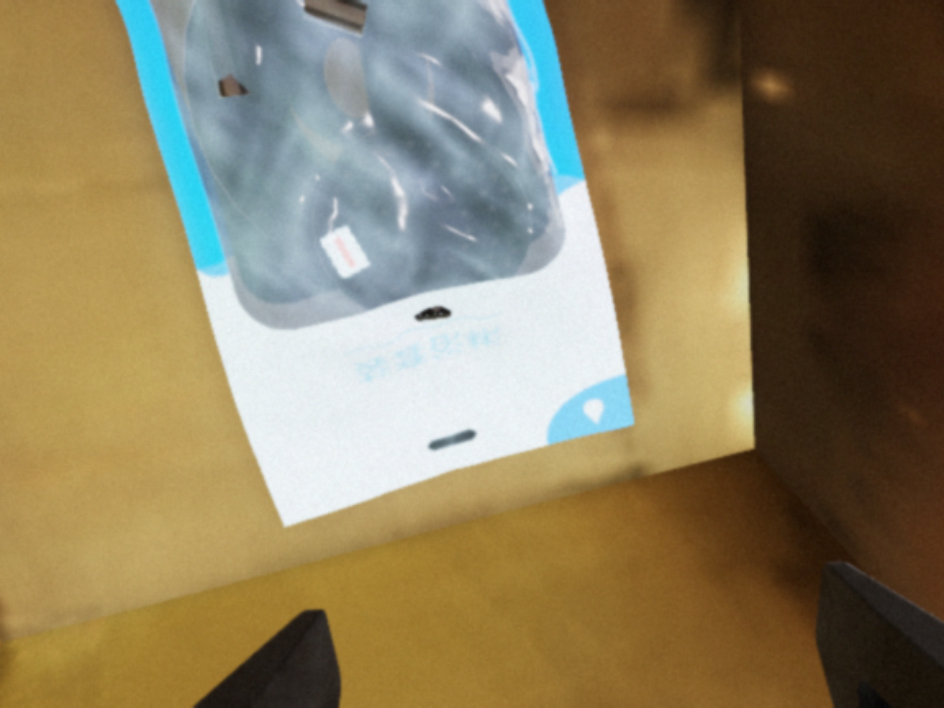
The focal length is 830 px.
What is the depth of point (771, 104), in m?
0.360
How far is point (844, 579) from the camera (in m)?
0.101
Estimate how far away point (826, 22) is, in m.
0.311
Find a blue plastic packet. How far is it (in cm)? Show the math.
Location: (344, 346)
Endpoints: (195, 265), (578, 153)
Apparent size = sqrt((578 - 195)^2 + (265 - 153)^2) = 399 px
Physical size: about 15.6 cm
Distance from the camera = focal length * physical size / apparent size = 830 * 15.6 / 399 = 32.5 cm
